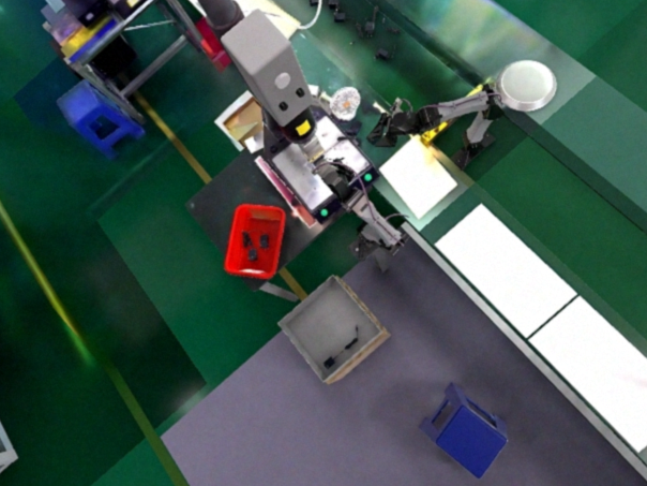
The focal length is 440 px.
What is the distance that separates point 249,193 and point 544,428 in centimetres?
202.8

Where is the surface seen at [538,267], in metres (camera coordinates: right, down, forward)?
(0.912, 0.105, 1.880)

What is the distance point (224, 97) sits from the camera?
10.783ft

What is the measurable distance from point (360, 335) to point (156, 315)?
152.8 centimetres

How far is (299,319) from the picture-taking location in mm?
2336

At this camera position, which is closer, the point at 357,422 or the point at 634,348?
the point at 634,348

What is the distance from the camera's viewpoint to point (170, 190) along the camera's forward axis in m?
3.20

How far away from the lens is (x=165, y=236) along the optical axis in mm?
3122

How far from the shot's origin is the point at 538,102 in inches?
79.27

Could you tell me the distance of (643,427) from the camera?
5.510ft

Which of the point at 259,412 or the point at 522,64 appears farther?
the point at 259,412

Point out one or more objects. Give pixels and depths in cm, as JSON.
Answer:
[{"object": "crate", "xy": [335, 313], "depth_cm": 230.5}, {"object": "small white fan", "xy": [341, 111], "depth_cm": 210.2}, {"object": "white sheet", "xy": [574, 351], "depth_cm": 178.2}]

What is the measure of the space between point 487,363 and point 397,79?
1.64 metres

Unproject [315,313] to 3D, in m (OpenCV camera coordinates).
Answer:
(-0.044, 0.376, 2.326)

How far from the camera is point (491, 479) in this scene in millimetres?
2393

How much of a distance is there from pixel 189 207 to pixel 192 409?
136.3 cm

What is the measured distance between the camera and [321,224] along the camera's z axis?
2109 mm

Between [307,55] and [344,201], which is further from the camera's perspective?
[307,55]
